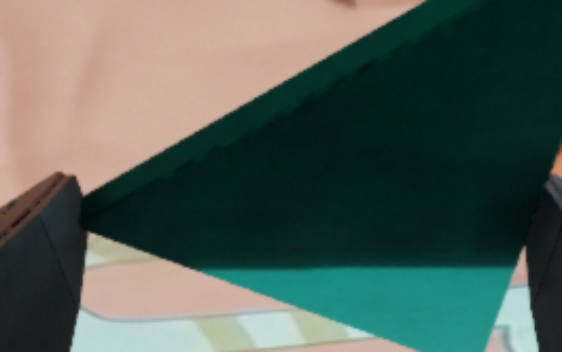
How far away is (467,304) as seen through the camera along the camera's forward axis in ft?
0.57

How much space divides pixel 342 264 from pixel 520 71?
0.176ft

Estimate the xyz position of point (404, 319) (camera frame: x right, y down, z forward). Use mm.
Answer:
(20, 23, 181)

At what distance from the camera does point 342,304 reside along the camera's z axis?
17.5cm

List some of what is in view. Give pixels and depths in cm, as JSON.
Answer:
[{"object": "green triangle tile", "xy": [410, 136], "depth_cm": 12.9}]

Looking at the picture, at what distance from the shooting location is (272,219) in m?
0.15

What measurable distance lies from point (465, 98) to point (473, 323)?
0.229ft

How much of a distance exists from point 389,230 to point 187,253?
29 millimetres

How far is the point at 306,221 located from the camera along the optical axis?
0.491 feet

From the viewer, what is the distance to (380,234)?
15.3 cm

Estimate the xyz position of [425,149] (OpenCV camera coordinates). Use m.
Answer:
(0.017, -0.003, 0.132)

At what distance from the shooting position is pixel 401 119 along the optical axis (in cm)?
12.6

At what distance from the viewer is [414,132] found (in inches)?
5.05

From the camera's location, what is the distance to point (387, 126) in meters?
0.13
